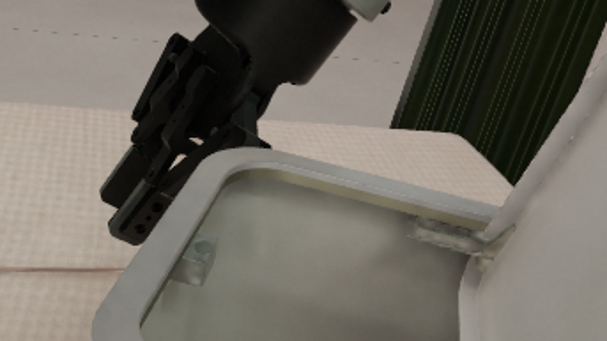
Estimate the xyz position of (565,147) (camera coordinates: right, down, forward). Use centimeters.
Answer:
(9.0, -0.8, 24.8)

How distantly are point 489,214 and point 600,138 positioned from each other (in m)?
0.06

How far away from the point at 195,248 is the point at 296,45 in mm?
156

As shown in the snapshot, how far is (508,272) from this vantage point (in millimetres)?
245

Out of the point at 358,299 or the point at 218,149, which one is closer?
the point at 358,299

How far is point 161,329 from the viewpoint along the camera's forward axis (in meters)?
0.25

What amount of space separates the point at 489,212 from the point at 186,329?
0.13 m

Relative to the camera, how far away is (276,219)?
293 mm

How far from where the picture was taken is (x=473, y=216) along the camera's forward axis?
0.27 metres

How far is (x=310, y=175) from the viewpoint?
0.895 ft

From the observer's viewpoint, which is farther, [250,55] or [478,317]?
[250,55]

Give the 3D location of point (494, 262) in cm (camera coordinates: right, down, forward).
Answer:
(7.0, 3.4, 26.4)

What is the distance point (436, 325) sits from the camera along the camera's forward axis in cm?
30.2

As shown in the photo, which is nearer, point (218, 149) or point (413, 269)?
point (413, 269)

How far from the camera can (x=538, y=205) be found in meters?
0.25

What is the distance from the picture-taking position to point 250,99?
35.7cm

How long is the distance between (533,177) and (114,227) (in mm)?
228
